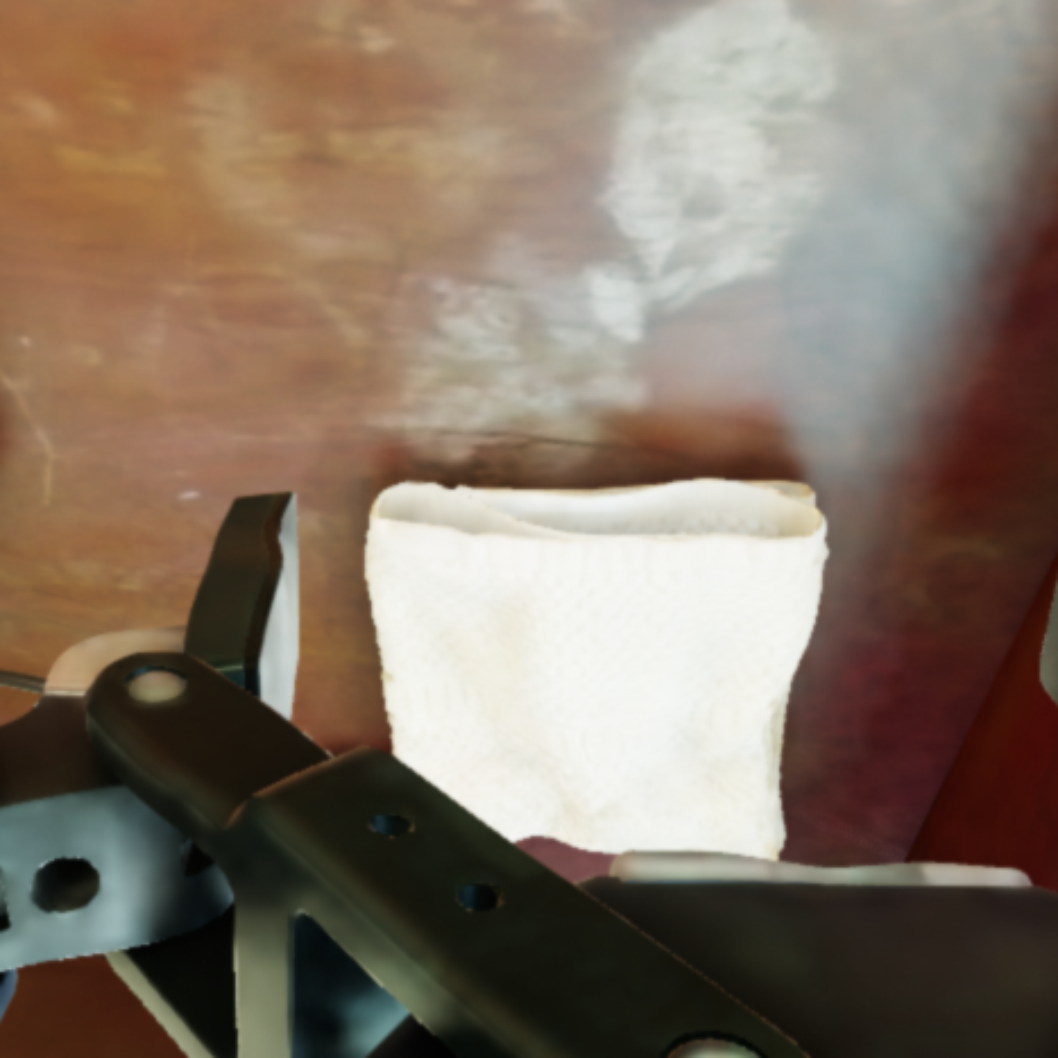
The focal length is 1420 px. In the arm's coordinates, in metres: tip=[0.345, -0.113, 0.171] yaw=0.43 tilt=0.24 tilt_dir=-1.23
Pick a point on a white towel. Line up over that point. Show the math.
White towel: at (651, 698)
Spot straight below the gripper: (584, 34)
Gap right in the picture ≈ 0.031 m
Gap up in the picture ≈ -0.169 m
Picture right, in the arm's axes = (cos(yaw), sin(yaw)) = (cos(0.43), sin(0.43)) = (0.909, 0.417)
Picture up, in the arm's axes = (-sin(yaw), cos(yaw)) = (-0.417, 0.909)
Move = gap right × picture right + gap up × picture up = 0.031 × (0.909, 0.417) + (-0.169) × (-0.417, 0.909) = (0.099, -0.141) m
Target = tip + move = (0.345, -0.113) + (0.099, -0.141) = (0.444, -0.254) m
Distance to move = √(0.099² + (-0.141)²) = 0.172 m
Already lined up (within 0.02 m)? 0.172 ≥ 0.02, so no
